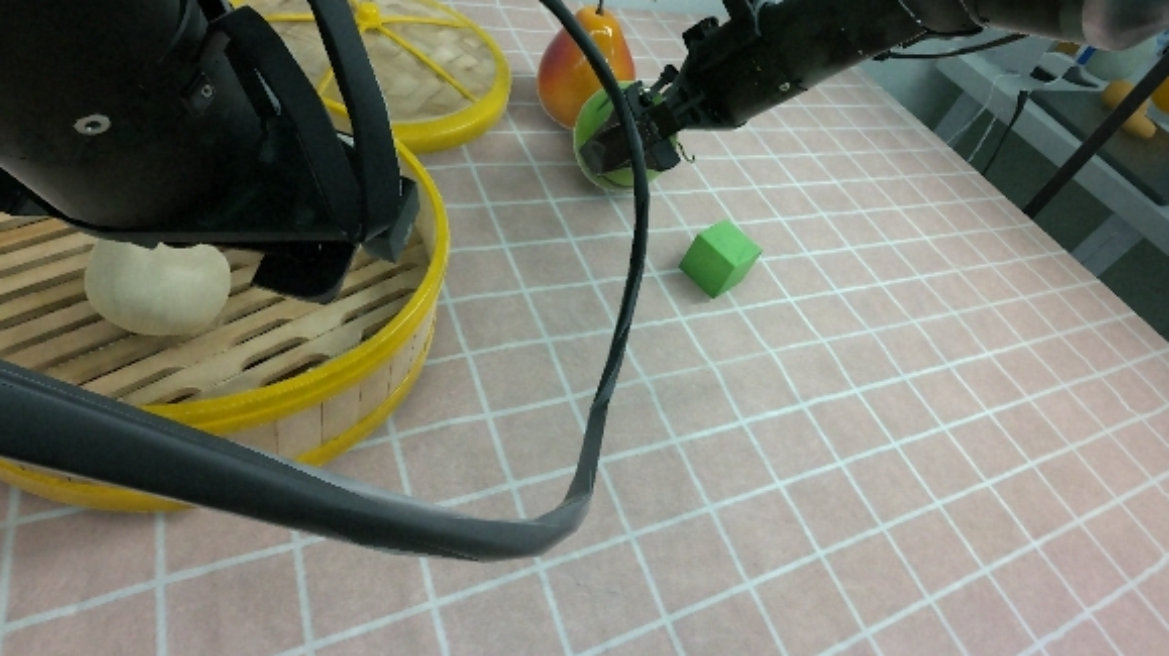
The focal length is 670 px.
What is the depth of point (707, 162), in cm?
57.4
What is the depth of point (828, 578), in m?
0.339
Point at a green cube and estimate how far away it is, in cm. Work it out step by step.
Location: (711, 265)
Endpoints: (696, 283), (741, 232)
Span in the image = √((741 − 696)² + (283 − 232)²) = 68 px
Physical span ≈ 4.7 cm
Distance = focal length × physical span ÷ span in the image = 670 × 4.7 ÷ 68 = 46.3 cm
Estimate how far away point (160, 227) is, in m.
0.173
